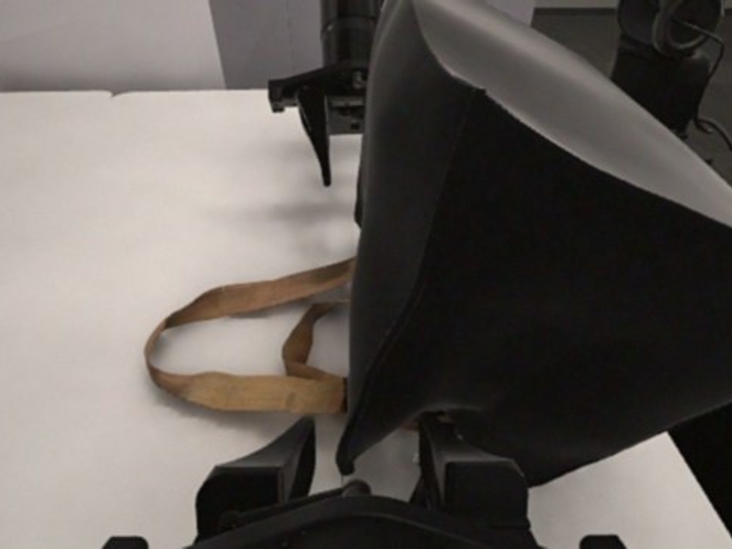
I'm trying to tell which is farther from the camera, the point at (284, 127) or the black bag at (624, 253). The point at (284, 127).
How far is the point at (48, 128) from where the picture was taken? 63.0 centimetres.
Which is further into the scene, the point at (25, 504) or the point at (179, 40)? The point at (179, 40).
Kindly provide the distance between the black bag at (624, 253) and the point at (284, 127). 59.4 centimetres.
